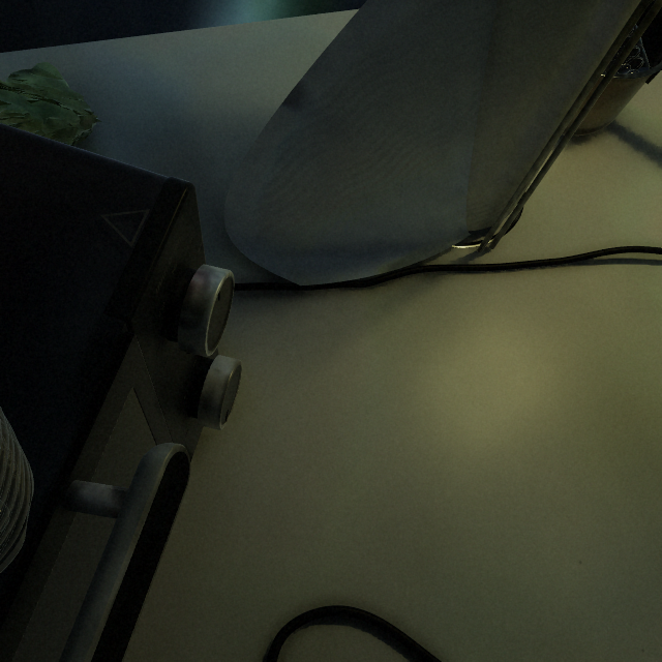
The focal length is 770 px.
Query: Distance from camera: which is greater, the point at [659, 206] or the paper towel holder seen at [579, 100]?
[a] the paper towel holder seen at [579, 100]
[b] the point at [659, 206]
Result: b
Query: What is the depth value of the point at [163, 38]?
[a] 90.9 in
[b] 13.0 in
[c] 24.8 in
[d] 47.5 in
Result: c
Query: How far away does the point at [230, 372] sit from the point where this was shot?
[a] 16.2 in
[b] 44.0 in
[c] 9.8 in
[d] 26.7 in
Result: a
